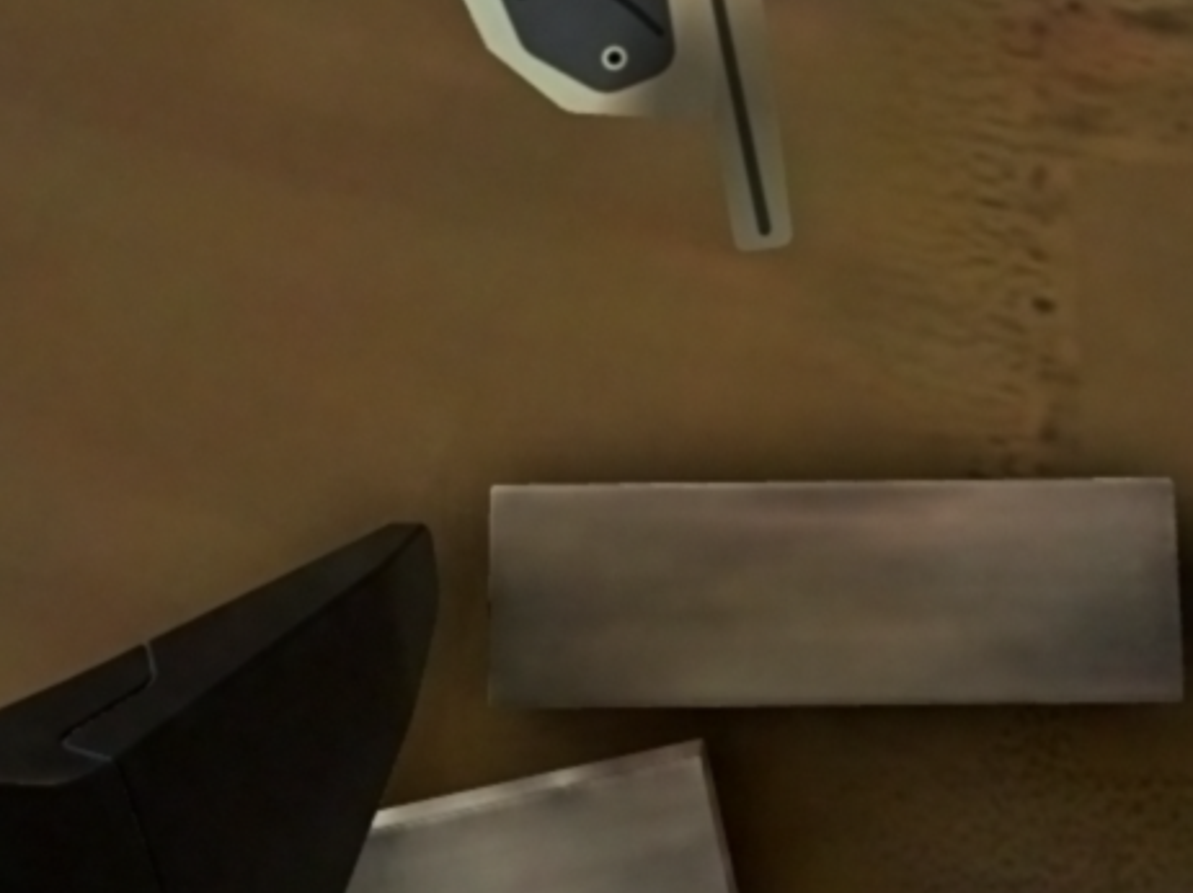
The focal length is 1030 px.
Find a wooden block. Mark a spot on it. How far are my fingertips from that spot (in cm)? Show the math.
Where the fingertips would meet: pixel (823, 567), depth ≈ 11.4 cm
Wooden block: pixel (657, 556), depth ≈ 11.2 cm
Ahead = object depth − fingertip depth = 11.2 − 11.4 = -0.2 cm
Right of the fingertips ≈ -1.8 cm
Down from the fingertips ≈ -0.1 cm
Distance = √(ahead² + right² + down²) = √((-0.2)² + (-1.8)² + (-0.1)²) = 1.8 cm
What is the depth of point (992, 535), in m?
0.112
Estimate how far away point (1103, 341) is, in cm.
12.9
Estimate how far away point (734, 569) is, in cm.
11.2
